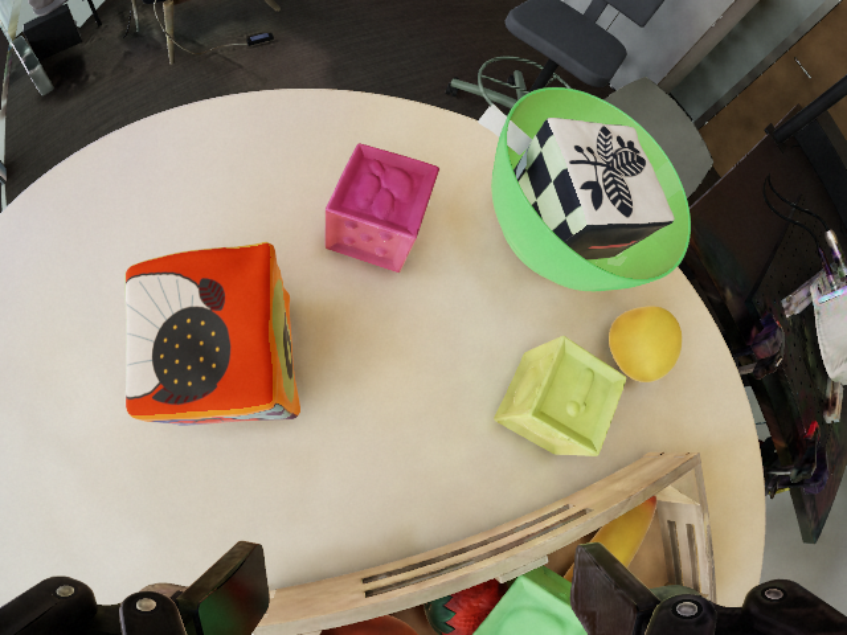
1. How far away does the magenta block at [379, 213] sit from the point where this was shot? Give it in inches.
About 8.8 inches
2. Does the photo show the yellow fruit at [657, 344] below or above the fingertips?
Above
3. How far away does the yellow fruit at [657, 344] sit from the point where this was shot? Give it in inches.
About 9.7 inches
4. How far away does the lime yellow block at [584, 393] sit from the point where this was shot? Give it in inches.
About 8.7 inches
